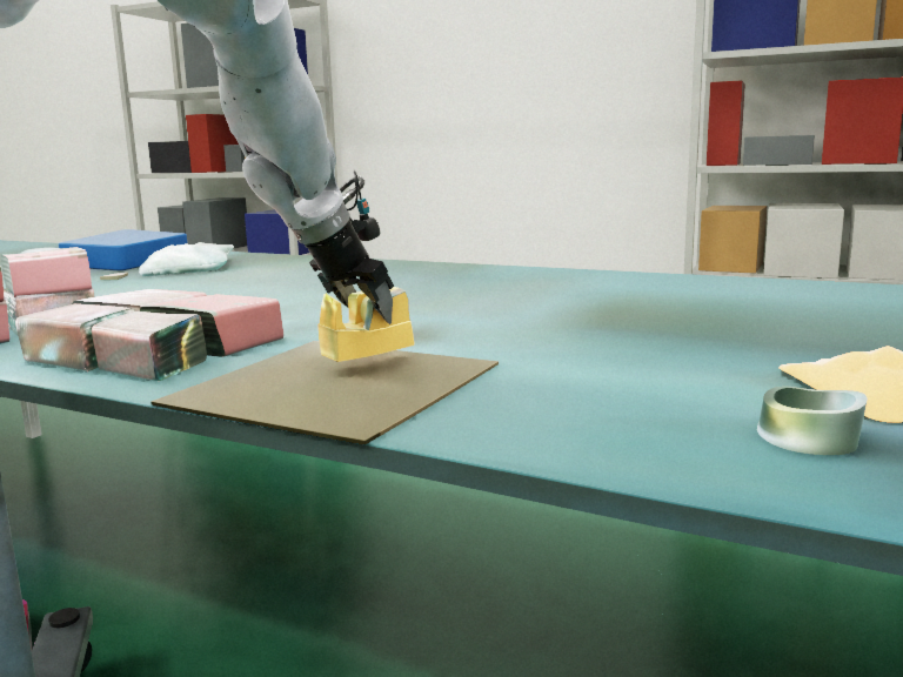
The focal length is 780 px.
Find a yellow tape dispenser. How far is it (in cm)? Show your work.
Position in the image: (348, 339)
Opposite edges: (318, 328), (410, 320)
Size in the image = sqrt((410 - 318)**2 + (328 - 320)**2) = 92 px
Actual size ~ 13.2 cm
Depth = focal length * actual size / size in the image = 780 * 13.2 / 92 = 111.9 cm
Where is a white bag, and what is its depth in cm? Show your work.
Position in the image: (196, 259)
Opposite edges: (143, 263), (227, 254)
Size in the image = sqrt((227 - 143)**2 + (263 - 254)**2) = 84 px
Actual size ~ 21.8 cm
Depth = focal length * actual size / size in the image = 780 * 21.8 / 84 = 202.4 cm
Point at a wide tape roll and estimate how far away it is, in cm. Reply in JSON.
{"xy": [828, 434], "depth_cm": 77.3}
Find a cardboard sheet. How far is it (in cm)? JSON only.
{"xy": [383, 383], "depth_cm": 103.3}
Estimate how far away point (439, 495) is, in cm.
241.1
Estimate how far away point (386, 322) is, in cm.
108.9
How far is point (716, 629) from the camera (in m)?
1.71
